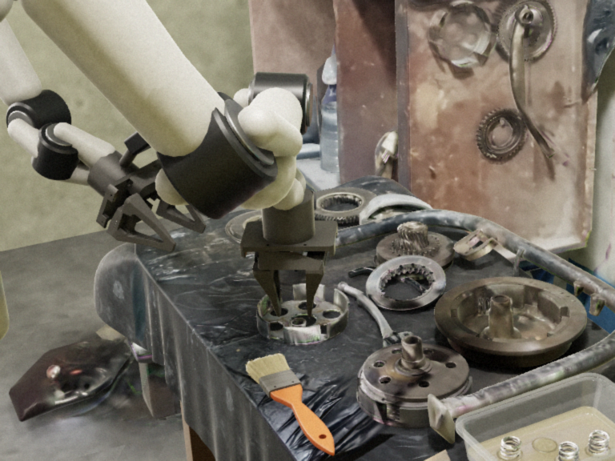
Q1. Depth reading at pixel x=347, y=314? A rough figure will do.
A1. 1.4 m

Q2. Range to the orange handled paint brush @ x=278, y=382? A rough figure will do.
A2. 1.3 m

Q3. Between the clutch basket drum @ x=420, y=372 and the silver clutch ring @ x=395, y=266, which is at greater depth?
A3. the silver clutch ring

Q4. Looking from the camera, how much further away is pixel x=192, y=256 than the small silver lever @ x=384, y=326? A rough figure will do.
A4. 0.2 m

